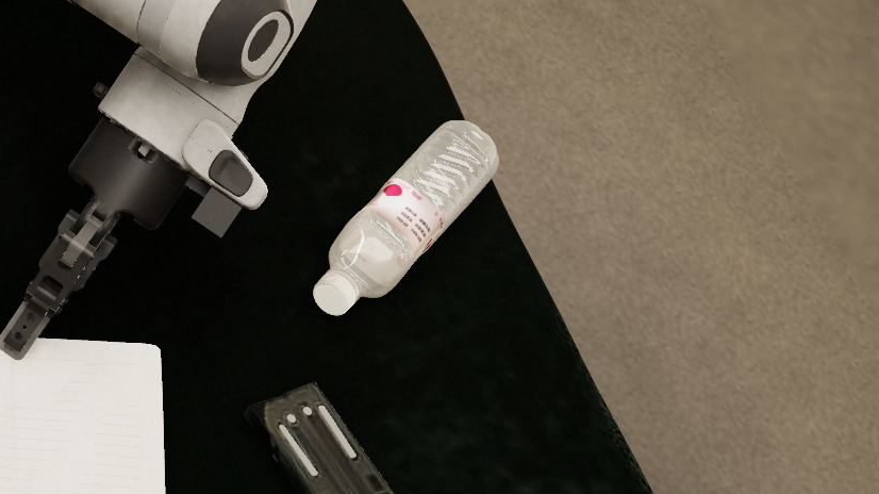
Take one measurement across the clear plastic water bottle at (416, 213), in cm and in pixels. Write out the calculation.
True span ≈ 5.9 cm
Opposite edges: (384, 184), (440, 235)
Span in pixels = √((440 − 384)² + (235 − 184)²) = 76 px
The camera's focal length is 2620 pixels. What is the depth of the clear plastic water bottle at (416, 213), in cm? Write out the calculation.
Depth = focal length × true span ÷ span in pixels = 2620 × 5.9 ÷ 76 = 203.4 cm
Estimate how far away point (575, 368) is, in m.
2.089
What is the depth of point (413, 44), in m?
2.217
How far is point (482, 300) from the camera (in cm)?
208.7
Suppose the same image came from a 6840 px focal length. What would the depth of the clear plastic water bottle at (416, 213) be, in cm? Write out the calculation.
Depth = focal length × true span ÷ span in pixels = 6840 × 5.9 ÷ 76 = 531.0 cm
